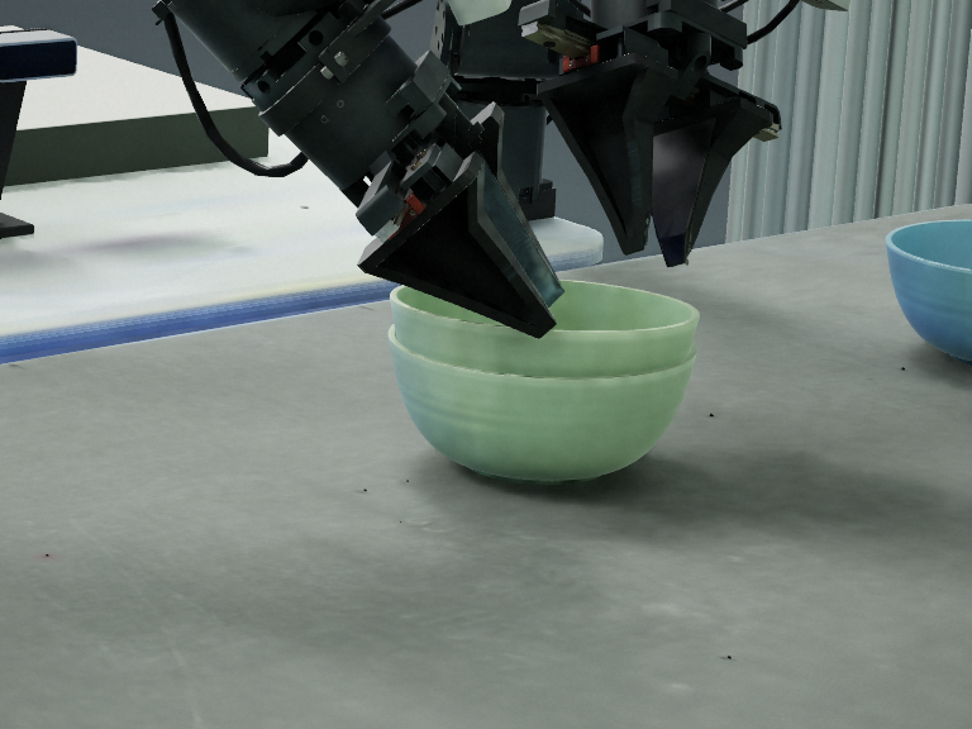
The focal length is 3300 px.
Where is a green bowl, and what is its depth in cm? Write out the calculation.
Pixel: (461, 425)
Endpoints: (402, 401), (674, 416)
Span in pixels = sqrt((674 - 402)**2 + (416 - 401)**2) = 272 px
Real span ~ 11.5 cm
Depth = focal length * real span / span in pixels = 3300 * 11.5 / 272 = 139.5 cm
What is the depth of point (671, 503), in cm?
139.0
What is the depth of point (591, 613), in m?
1.246
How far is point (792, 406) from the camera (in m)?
1.552
